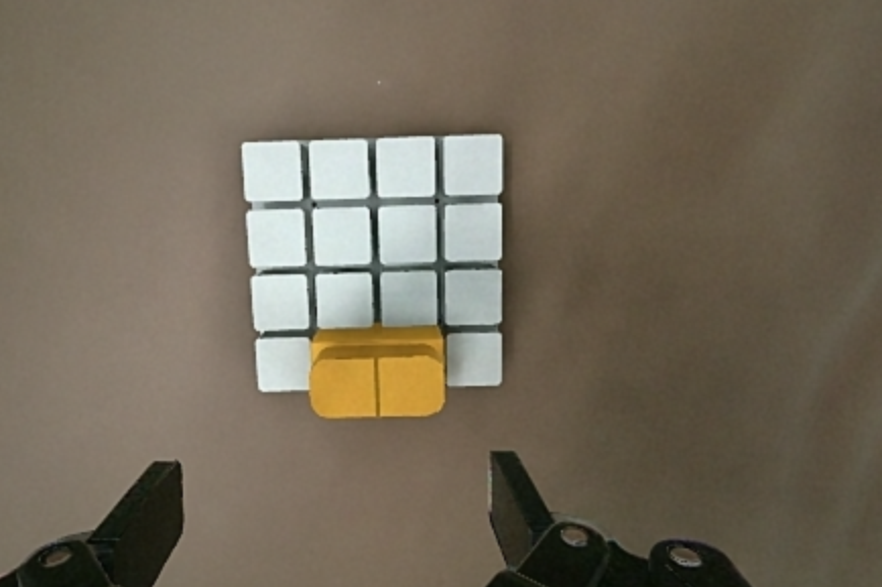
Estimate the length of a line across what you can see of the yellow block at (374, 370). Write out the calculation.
True size ≈ 5.9 cm
Opposite edges: (309, 372), (444, 368)
Size in pixels = √((444 − 309)² + (372 − 368)²) = 135 px
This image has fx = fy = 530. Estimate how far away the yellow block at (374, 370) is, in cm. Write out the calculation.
Depth = focal length × true size ÷ size in pixels = 530 × 5.9 ÷ 135 = 23.2 cm
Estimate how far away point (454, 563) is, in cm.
31.2
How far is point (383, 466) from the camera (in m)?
0.303
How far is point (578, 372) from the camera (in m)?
0.293
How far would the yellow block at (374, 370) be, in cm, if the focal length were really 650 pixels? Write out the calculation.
Depth = focal length × true size ÷ size in pixels = 650 × 5.9 ÷ 135 = 28.4 cm
